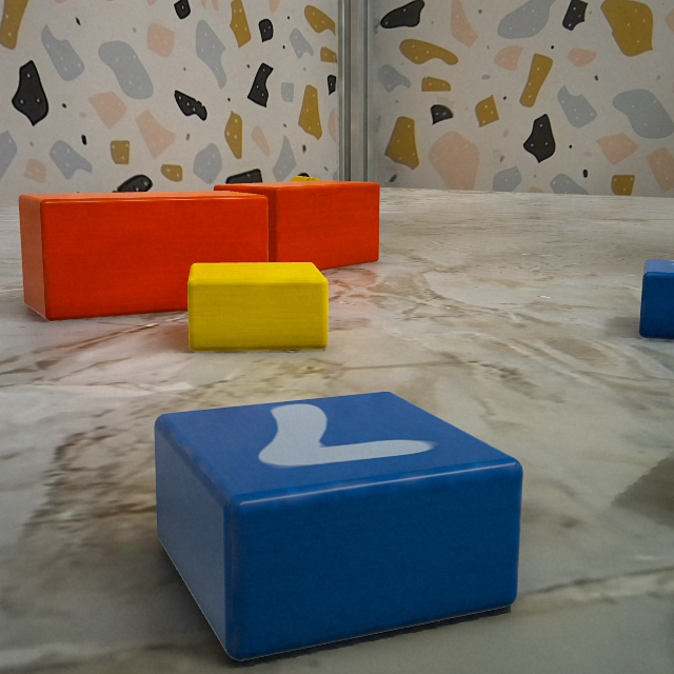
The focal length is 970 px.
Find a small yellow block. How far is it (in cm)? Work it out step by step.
Location: (241, 308)
Opposite edges: (187, 307), (328, 305)
Apparent size = sqrt((328 - 187)^2 + (307 - 305)^2) = 141 px
Physical size: about 2.9 cm
Distance from the camera = focal length * physical size / apparent size = 970 * 2.9 / 141 = 20.0 cm
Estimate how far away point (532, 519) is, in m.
0.111
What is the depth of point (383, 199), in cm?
76.2
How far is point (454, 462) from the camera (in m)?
0.086
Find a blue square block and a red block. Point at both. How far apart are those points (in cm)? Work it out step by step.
Blue square block: pixel (374, 528), depth: about 8.2 cm
Red block: pixel (142, 231), depth: about 23.7 cm
Difference across the image: about 6.6 cm
Depth difference = 23.7 - 8.2 = 15.5 cm
Straight-line distance = sqrt(difference across the image^2 + depth difference^2) = sqrt(6.6^2 + 15.5^2) = 16.8 cm
